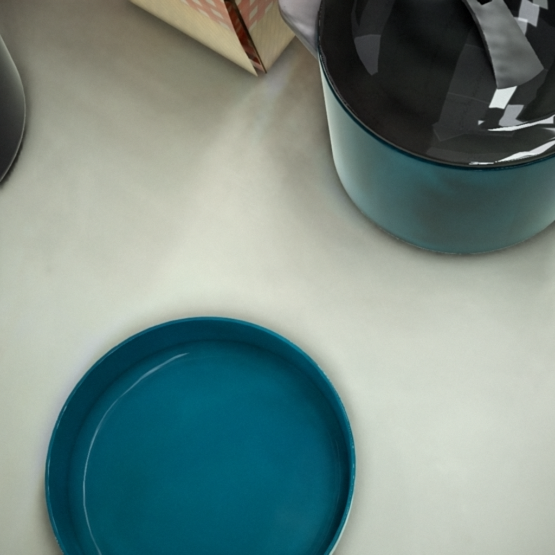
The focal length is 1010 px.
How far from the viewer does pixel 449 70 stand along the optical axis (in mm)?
341

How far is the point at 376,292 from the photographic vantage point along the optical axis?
0.41 metres

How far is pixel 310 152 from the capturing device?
1.438 feet

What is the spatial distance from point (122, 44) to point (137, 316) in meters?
0.13

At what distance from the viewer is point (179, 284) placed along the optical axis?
42.1 centimetres

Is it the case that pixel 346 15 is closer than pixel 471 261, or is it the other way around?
pixel 346 15

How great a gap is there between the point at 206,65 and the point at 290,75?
0.127ft

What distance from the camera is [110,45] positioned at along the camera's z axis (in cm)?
46.8

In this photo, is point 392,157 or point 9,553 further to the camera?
point 9,553

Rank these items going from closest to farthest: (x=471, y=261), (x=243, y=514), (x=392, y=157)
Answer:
(x=392, y=157) → (x=243, y=514) → (x=471, y=261)

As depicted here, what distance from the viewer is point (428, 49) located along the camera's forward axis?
1.131 feet

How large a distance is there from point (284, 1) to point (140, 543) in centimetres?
20.8

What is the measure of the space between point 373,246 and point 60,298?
0.13 meters

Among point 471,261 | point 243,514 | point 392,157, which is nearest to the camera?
point 392,157

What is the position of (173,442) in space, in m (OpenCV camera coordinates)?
(-0.041, 0.064, 0.394)

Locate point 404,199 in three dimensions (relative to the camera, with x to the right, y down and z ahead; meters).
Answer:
(0.047, -0.029, 0.376)

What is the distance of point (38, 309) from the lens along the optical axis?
1.384ft

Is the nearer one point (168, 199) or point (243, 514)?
point (243, 514)

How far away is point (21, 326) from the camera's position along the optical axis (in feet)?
1.38

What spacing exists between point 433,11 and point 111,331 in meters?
0.18

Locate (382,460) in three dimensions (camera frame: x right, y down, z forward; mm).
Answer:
(40, 70, 386)

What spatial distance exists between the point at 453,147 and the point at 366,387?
0.11 metres

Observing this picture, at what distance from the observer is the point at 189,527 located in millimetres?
381
